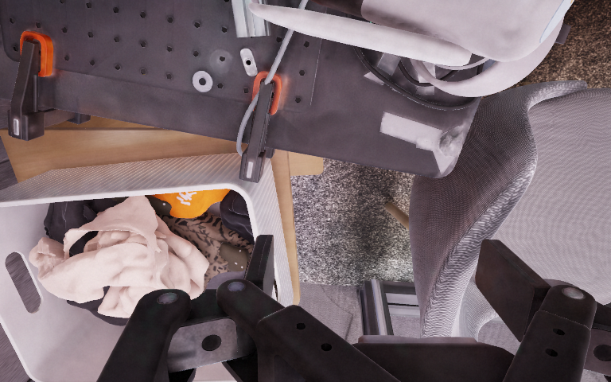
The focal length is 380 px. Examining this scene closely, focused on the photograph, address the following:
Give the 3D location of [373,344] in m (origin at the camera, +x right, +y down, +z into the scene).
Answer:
(0.017, 0.038, 0.094)

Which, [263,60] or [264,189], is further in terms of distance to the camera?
[264,189]

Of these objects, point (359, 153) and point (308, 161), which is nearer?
point (359, 153)

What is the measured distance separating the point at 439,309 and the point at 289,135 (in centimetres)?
25.0

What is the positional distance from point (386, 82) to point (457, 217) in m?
0.198

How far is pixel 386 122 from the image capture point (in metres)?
0.377

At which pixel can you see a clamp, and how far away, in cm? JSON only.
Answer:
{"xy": [258, 122], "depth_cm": 35.1}

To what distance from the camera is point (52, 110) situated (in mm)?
405

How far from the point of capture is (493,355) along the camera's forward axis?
0.091 metres

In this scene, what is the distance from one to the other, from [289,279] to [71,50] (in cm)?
41.9

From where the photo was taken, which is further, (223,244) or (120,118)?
(223,244)

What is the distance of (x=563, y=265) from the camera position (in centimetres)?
76.7

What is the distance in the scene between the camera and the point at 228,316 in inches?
4.27

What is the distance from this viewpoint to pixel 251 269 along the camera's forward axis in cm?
12.7

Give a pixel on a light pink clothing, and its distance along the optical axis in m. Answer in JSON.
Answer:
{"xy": [124, 238], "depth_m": 0.487}

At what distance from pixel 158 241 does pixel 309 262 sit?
38.59 inches

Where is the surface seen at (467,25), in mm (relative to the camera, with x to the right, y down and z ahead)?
(66, -68, 156)

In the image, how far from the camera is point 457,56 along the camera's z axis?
0.174 metres

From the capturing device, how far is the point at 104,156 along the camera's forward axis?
0.581m

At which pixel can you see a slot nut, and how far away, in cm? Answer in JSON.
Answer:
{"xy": [249, 55], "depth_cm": 35.0}
